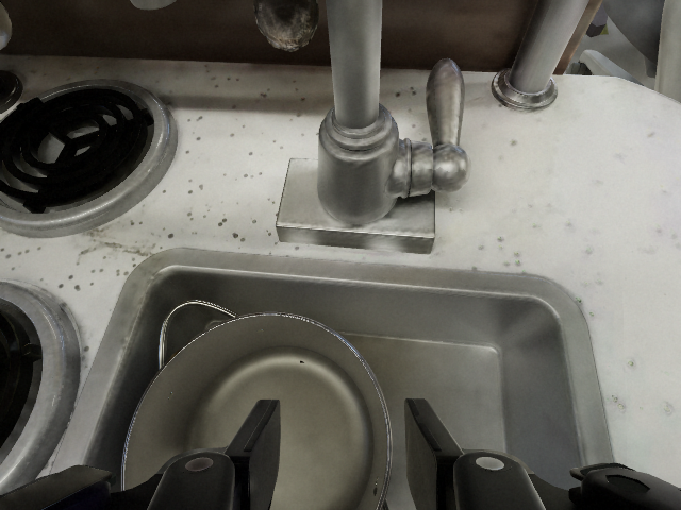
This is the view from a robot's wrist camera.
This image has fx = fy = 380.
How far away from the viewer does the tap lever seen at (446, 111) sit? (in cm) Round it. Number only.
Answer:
20
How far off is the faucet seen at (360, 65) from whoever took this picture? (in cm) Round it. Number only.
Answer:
14
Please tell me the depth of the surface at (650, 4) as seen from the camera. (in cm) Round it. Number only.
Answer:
54
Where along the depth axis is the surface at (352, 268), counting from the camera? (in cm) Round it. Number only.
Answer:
22
